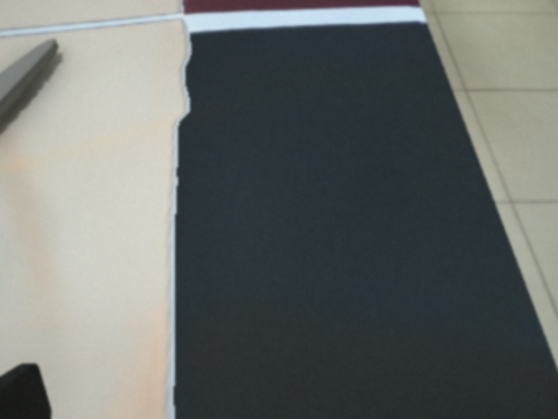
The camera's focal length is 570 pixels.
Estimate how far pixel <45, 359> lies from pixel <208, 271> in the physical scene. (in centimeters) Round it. ~6 centimeters
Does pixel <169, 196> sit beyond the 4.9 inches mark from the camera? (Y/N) Y
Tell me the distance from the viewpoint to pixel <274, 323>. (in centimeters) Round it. ~20 centimeters
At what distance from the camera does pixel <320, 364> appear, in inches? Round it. ~8 inches
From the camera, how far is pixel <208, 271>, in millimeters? ~219 millimeters
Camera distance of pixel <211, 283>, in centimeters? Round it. ~22 centimeters
